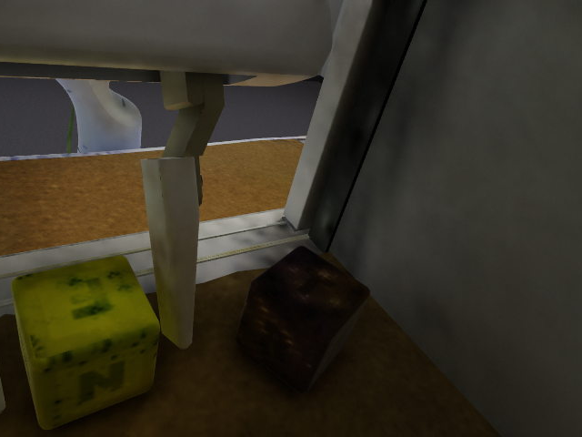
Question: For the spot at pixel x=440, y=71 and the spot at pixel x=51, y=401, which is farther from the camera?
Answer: the spot at pixel x=440, y=71

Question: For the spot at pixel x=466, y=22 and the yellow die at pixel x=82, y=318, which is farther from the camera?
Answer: the spot at pixel x=466, y=22

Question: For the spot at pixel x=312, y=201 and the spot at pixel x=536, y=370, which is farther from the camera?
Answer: the spot at pixel x=312, y=201

